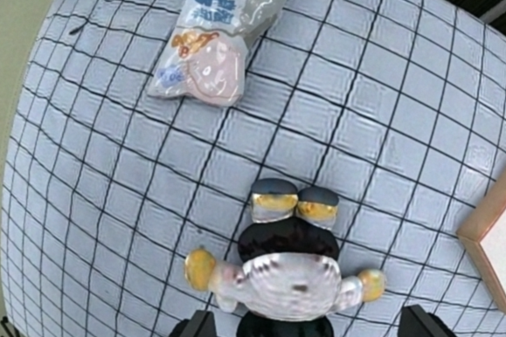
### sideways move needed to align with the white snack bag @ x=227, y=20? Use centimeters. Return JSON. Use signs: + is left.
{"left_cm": 7}

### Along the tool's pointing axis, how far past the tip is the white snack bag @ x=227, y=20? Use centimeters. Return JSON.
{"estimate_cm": 10}

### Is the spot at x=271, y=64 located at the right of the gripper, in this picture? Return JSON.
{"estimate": false}

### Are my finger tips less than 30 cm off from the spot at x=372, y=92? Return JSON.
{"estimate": true}

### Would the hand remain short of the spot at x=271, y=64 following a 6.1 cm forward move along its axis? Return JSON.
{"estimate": true}

